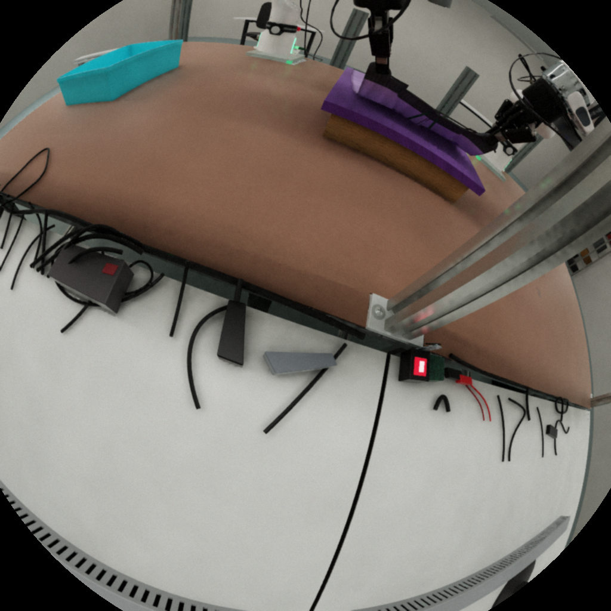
Operator: how far is it the small black box at (431, 365) to the blue bin at (158, 70)
I need it in m.
Robot: 0.943 meters
Operator: How far apart, point to point, are the point at (189, 148) and the grey block at (312, 363), in m?
Robot: 0.357 meters
Operator: Can you tell if the small black box at (431, 365) is closer to the camera than the blue bin at (158, 70)?
Robot: yes
Operator: Any idea how far the point at (159, 463) is from the cloth at (402, 100), in m?
Robot: 0.624 meters
Operator: Quick one: depth of the power brick at (87, 278), in m?
Robot: 0.175 meters
